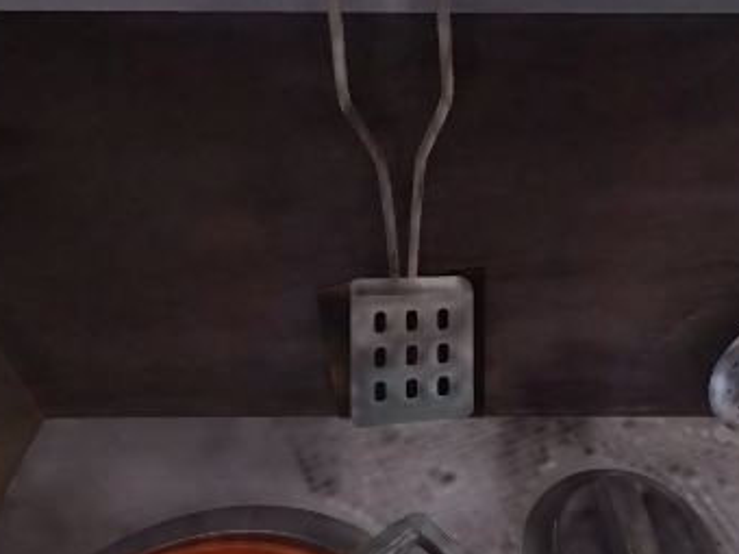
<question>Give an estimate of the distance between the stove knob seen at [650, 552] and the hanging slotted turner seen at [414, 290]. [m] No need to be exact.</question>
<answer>0.09 m</answer>
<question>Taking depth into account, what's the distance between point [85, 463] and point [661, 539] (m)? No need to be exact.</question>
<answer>0.17 m</answer>
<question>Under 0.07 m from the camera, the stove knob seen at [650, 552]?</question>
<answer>No</answer>
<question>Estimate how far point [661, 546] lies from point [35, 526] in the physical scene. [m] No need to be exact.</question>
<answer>0.18 m</answer>
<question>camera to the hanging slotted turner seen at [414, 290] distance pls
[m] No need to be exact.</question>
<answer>0.17 m</answer>
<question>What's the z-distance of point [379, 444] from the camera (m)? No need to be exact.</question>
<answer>0.22 m</answer>
